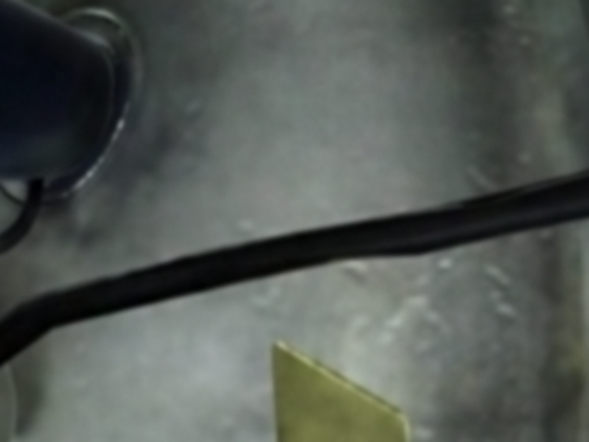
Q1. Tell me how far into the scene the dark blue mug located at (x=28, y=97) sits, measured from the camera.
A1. Along the camera's viewing axis, the dark blue mug located at (x=28, y=97) is 0.150m out.

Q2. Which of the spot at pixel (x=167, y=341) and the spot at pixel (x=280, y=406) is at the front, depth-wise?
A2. Between the spot at pixel (x=167, y=341) and the spot at pixel (x=280, y=406), the one closer to the camera is the spot at pixel (x=280, y=406).

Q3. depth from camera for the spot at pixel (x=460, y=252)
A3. The spot at pixel (x=460, y=252) appears at a camera distance of 0.166m.

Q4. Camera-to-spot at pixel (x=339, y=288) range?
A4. Seen from the camera, the spot at pixel (x=339, y=288) lies at a depth of 0.175m.

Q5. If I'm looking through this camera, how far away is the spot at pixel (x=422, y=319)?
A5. Along the camera's viewing axis, the spot at pixel (x=422, y=319) is 0.167m out.

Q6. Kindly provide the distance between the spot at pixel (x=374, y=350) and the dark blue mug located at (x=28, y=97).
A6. The estimated distance from the dark blue mug located at (x=28, y=97) to the spot at pixel (x=374, y=350) is 0.179m.

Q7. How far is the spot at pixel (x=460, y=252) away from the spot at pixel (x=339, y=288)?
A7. The actual distance between the spot at pixel (x=460, y=252) and the spot at pixel (x=339, y=288) is close to 0.052m.

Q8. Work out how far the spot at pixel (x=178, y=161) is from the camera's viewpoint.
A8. The spot at pixel (x=178, y=161) sits 0.194m from the camera.

